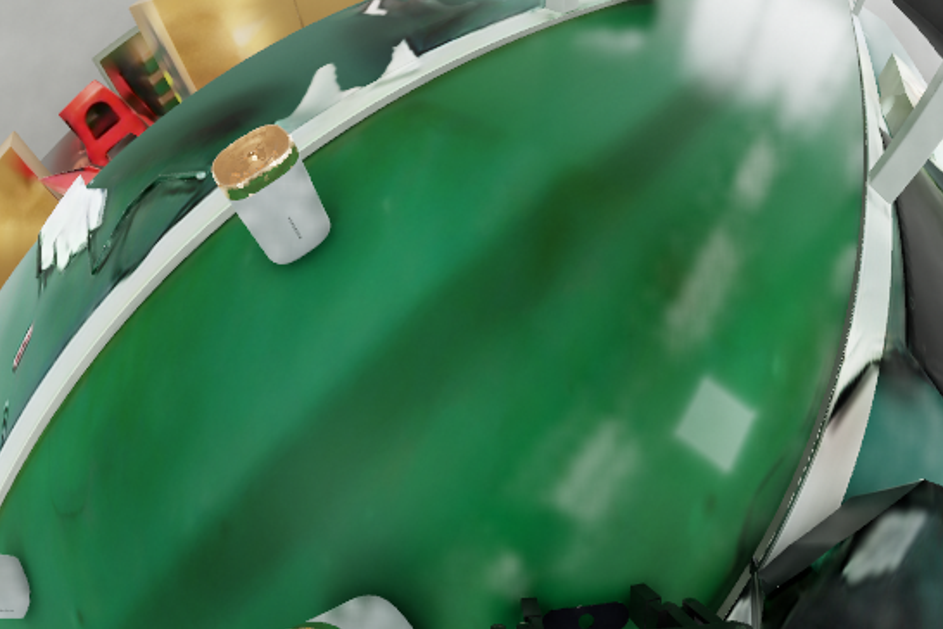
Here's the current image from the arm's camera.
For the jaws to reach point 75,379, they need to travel 367 mm to the left, 107 mm up and 28 mm forward.
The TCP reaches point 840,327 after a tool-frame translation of 213 mm to the right, 143 mm up and 34 mm forward.
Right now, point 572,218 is 225 mm from the gripper tips.
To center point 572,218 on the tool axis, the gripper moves 11 mm to the right and 219 mm up.
